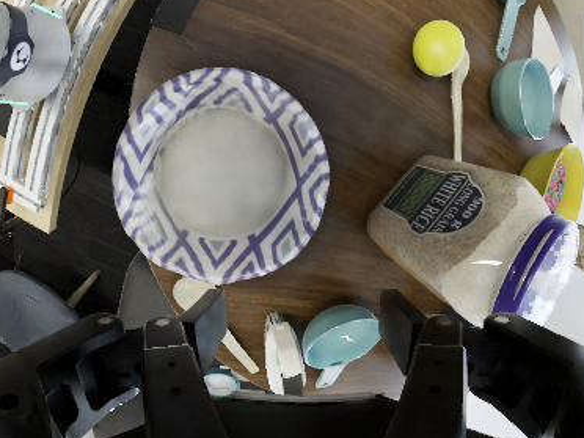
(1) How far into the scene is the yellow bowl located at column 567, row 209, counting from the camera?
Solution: Approximately 28.9 cm
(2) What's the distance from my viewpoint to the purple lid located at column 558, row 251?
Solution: Approximately 11.1 cm
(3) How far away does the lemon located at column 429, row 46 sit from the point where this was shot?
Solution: Approximately 17.4 cm
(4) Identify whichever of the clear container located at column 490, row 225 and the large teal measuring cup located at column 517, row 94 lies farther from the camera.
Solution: The large teal measuring cup
